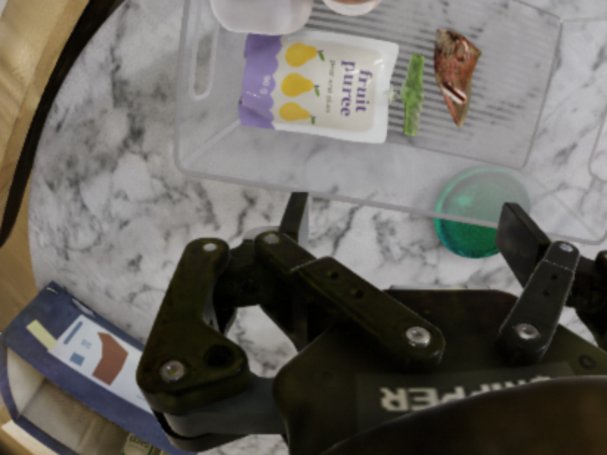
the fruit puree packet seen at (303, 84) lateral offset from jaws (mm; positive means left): 55
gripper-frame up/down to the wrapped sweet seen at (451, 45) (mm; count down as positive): -73
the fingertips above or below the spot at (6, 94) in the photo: below
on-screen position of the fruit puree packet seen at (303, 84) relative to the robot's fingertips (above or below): above
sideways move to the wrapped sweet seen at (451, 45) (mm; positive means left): -53
